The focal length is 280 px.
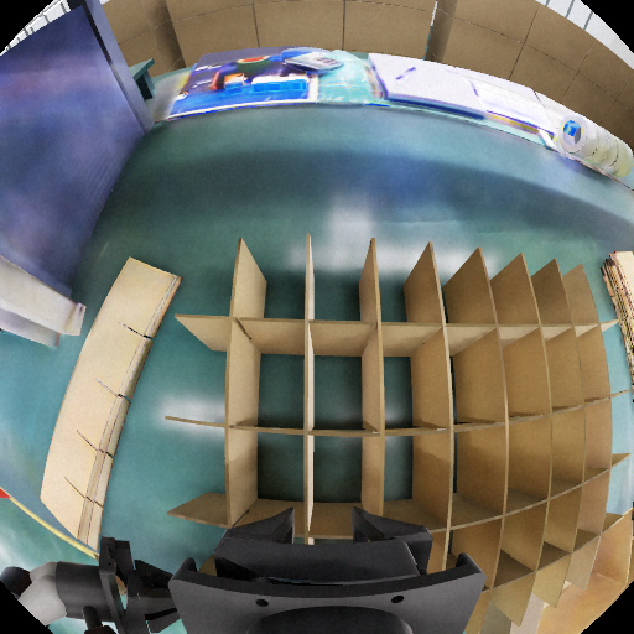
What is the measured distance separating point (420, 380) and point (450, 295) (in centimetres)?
11.6

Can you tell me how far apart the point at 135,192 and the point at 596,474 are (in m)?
0.786

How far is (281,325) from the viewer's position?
22.9 cm

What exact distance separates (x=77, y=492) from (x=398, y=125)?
816 millimetres

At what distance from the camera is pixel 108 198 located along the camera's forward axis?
1.346 ft

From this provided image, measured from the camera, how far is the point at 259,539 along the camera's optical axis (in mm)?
81

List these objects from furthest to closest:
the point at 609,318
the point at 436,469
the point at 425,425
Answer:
the point at 609,318 > the point at 425,425 > the point at 436,469

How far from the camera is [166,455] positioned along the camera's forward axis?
0.277 metres

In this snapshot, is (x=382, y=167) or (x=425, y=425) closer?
(x=425, y=425)

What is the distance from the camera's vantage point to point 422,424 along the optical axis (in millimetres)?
256

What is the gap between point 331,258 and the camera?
352 millimetres

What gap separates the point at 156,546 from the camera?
0.235 m

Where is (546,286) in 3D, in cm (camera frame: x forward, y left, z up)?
(26.1, -27.5, 3.6)

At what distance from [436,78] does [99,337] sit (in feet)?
2.914

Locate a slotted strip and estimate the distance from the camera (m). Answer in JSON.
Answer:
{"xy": [109, 343], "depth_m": 0.310}

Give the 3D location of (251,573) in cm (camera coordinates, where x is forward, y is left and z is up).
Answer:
(6.6, 2.2, -8.6)

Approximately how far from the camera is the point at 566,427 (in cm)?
20.9

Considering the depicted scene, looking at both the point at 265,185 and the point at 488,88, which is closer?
the point at 265,185
